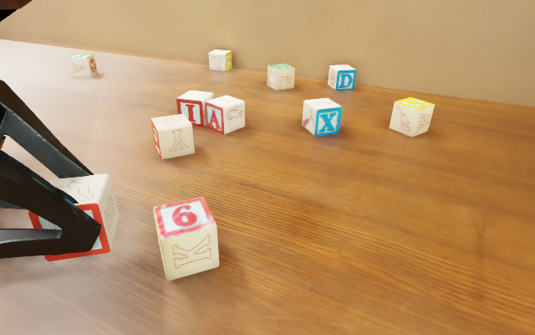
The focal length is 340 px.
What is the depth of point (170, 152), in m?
0.298
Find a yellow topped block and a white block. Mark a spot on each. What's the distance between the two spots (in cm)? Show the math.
Yellow topped block: at (416, 118), depth ~ 34.4 cm
White block: at (223, 59), depth ~ 56.5 cm
Offset in the image plane ~ 25.9 cm
Depth offset = 56.5 - 34.4 = 22.1 cm
Total distance = sqrt(offset in the image plane**2 + depth offset**2) = sqrt(25.9**2 + 22.1**2) = 34.0 cm
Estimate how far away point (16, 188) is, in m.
0.135
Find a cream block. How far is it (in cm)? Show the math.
Location: (190, 244)
Edges: (180, 201), (195, 272)
Span in pixels = sqrt((195 - 180)**2 + (272 - 201)**2) = 73 px
True span ~ 4.1 cm
Depth = focal length * true span / span in pixels = 340 * 4.1 / 73 = 19.1 cm
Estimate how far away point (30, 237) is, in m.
0.150
